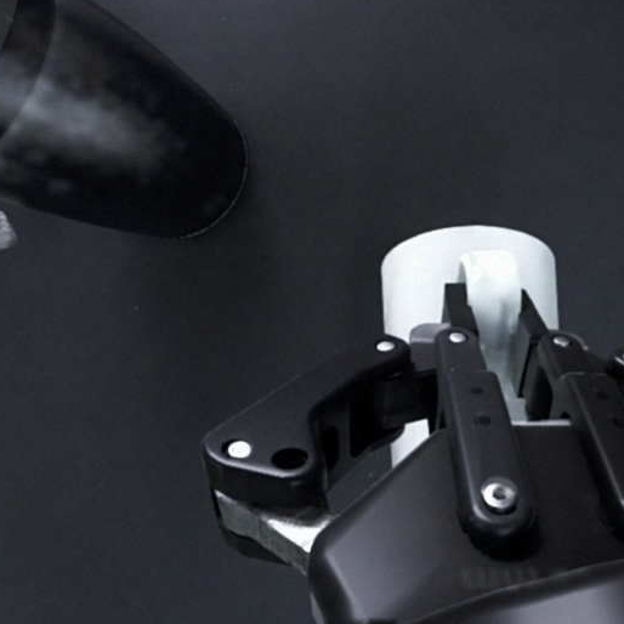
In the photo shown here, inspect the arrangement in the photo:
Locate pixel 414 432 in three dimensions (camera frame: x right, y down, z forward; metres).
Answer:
(0.039, 0.047, 0.182)

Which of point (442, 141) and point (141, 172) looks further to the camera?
point (442, 141)

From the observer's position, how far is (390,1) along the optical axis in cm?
28.7

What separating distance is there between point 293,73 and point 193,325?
7.02 inches

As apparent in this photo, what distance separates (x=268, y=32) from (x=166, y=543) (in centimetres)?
37.5

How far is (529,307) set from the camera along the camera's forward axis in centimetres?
14.1

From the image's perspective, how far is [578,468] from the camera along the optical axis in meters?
0.08

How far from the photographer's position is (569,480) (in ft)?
0.25

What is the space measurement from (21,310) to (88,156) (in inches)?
9.57

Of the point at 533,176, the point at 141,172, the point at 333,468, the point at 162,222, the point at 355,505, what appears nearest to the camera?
the point at 355,505

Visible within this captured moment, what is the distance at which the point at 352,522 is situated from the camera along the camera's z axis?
74 millimetres

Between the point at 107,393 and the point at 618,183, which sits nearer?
the point at 618,183

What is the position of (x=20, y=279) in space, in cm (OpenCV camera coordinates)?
(-23.1, -2.6, 34.3)

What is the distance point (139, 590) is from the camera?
35.0 cm

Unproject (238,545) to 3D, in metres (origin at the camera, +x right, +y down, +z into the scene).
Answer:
(-0.016, 0.047, 0.092)

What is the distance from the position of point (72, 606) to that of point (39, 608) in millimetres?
50

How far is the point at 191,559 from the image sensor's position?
1.110 ft

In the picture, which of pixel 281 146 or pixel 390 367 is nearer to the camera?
pixel 390 367

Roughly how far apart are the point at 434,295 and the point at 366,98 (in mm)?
168

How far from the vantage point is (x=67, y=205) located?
0.18 metres

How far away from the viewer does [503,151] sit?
28.3 cm

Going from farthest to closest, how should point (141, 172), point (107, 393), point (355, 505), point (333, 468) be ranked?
1. point (107, 393)
2. point (141, 172)
3. point (333, 468)
4. point (355, 505)

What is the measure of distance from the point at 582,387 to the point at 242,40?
31.3 cm
